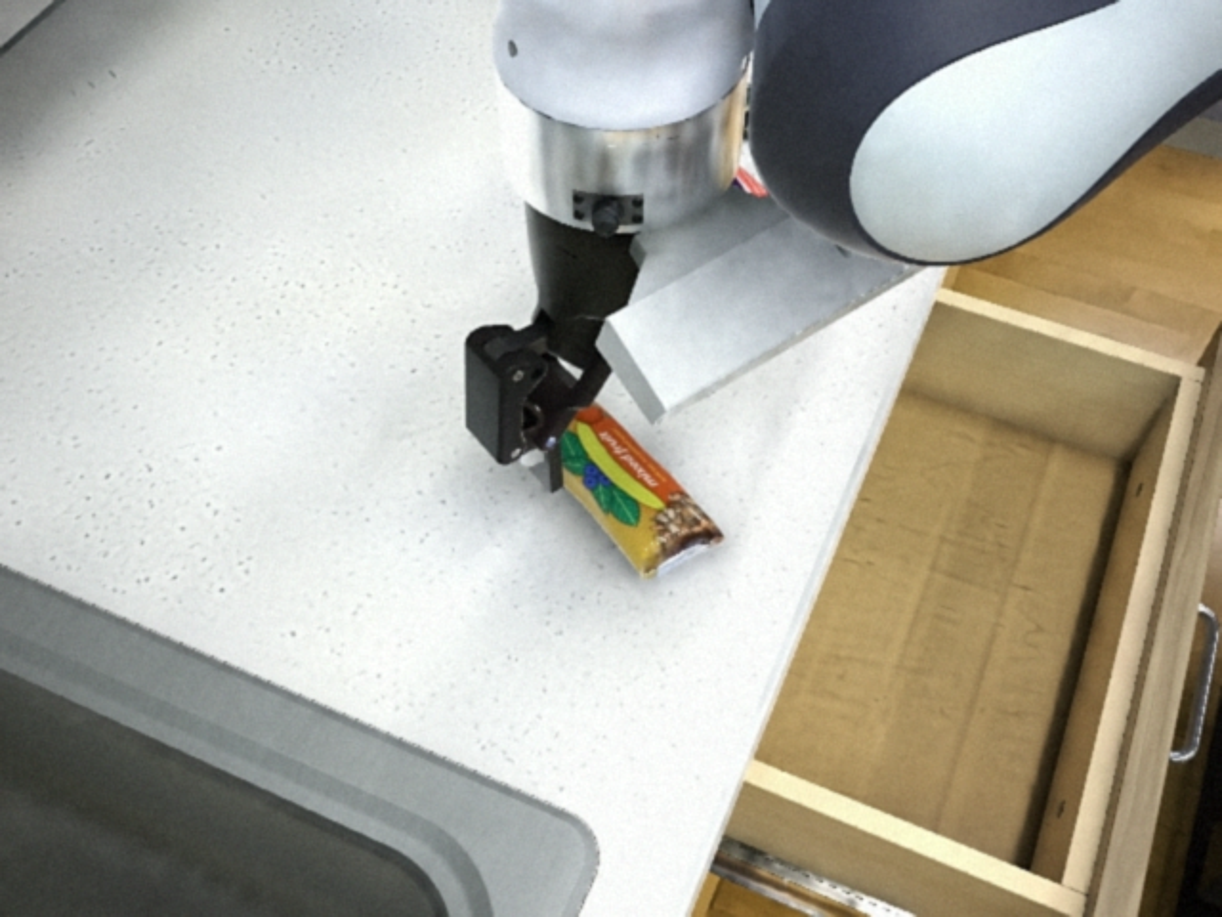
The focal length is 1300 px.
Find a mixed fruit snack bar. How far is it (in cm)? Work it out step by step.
Location: (632, 493)
Endpoints: (598, 523), (662, 466)
Size in the image = sqrt((662 - 598)^2 + (523 - 466)^2) = 86 px
Physical size ≈ 4.3 cm
Distance from the camera = focal length * physical size / size in the image = 1300 * 4.3 / 86 = 65.0 cm
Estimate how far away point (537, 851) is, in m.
0.547
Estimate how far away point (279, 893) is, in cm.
64.7
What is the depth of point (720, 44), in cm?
41.5
